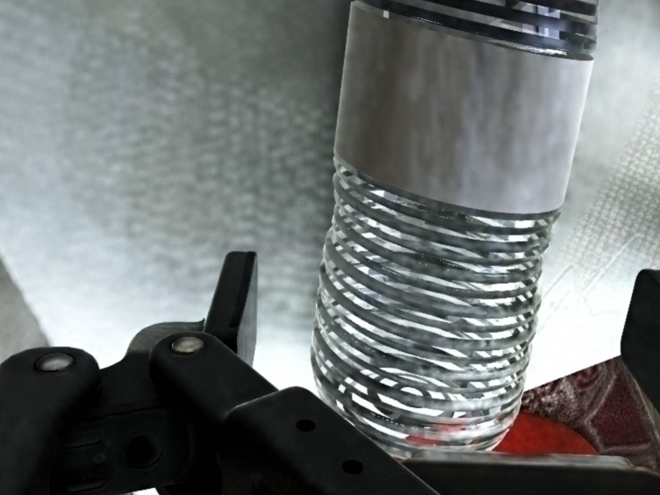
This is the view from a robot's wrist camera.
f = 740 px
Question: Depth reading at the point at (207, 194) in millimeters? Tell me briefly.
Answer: It's roughly 250 millimeters from the lens.

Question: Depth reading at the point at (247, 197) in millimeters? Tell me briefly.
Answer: It's roughly 252 millimeters from the lens.

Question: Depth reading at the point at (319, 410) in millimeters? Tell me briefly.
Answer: It's roughly 94 millimeters from the lens.

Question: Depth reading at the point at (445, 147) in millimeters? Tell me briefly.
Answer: It's roughly 189 millimeters from the lens.

